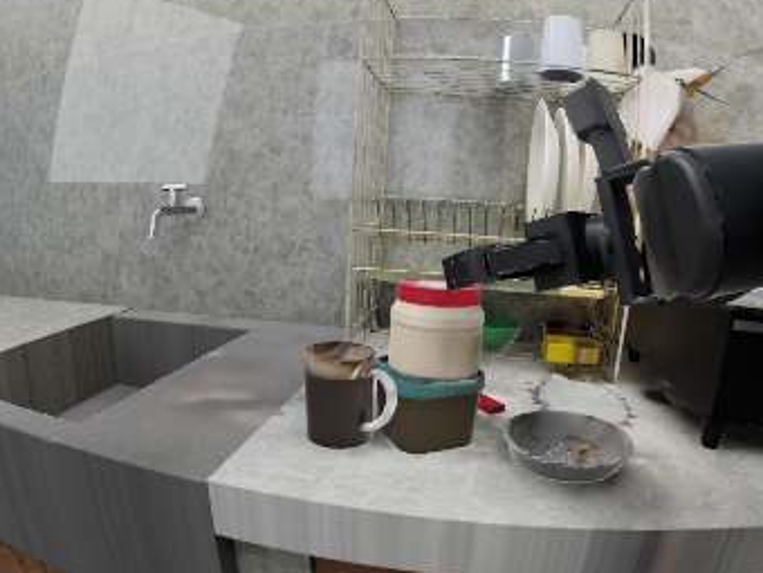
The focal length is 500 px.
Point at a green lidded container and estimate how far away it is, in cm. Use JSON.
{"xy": [425, 434], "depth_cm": 46.4}
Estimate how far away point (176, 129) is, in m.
0.926
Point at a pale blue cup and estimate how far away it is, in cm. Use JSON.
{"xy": [559, 46], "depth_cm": 62.0}
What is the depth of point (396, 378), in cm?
45.9
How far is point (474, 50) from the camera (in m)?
0.829
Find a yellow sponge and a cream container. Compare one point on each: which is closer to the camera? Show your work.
Yellow sponge: pixel (573, 353), depth: about 75.8 cm
Cream container: pixel (414, 331), depth: about 45.2 cm
Compare the depths: 45.2 < 75.8
Answer: cream container
